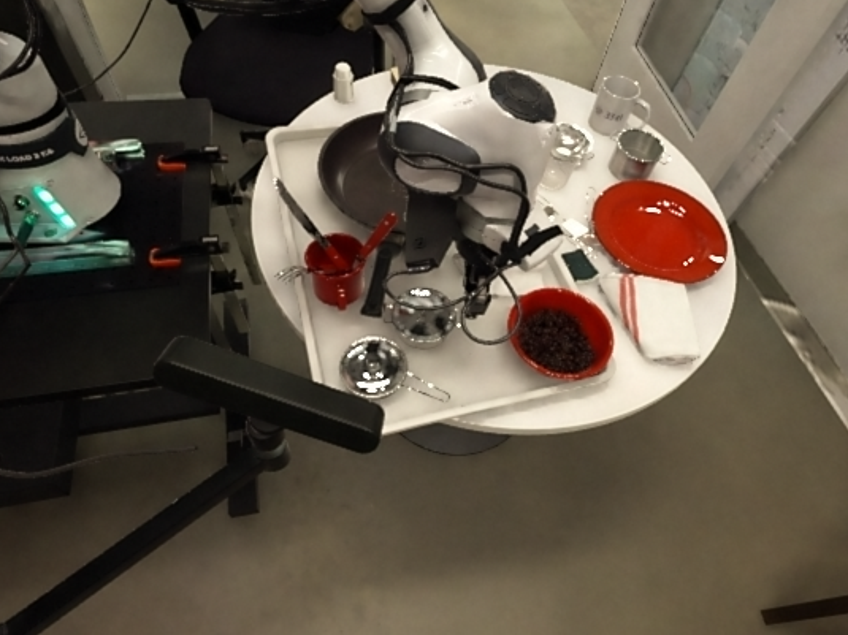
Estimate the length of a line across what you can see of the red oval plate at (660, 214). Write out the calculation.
Actual span ~ 25.9 cm
Edges: (591, 216), (727, 245)
Span in pixels = sqrt((727 - 591)**2 + (245 - 216)**2) = 139 px
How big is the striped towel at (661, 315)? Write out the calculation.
Actual span ~ 17.1 cm
Edges: (633, 274), (692, 362)
Span in pixels = sqrt((692 - 633)**2 + (362 - 274)**2) = 106 px
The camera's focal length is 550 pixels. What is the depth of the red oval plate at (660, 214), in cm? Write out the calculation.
Distance from the camera = focal length * actual span / span in pixels = 550 * 25.9 / 139 = 102.5 cm
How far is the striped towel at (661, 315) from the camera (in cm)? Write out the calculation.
Distance from the camera = focal length * actual span / span in pixels = 550 * 17.1 / 106 = 88.7 cm
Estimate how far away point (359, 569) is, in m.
1.339
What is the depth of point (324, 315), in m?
0.859
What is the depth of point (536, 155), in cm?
53.9
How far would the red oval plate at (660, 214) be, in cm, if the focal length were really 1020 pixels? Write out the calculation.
Distance from the camera = focal length * actual span / span in pixels = 1020 * 25.9 / 139 = 190.1 cm
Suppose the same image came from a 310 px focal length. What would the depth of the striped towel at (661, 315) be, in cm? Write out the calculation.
Distance from the camera = focal length * actual span / span in pixels = 310 * 17.1 / 106 = 50.0 cm
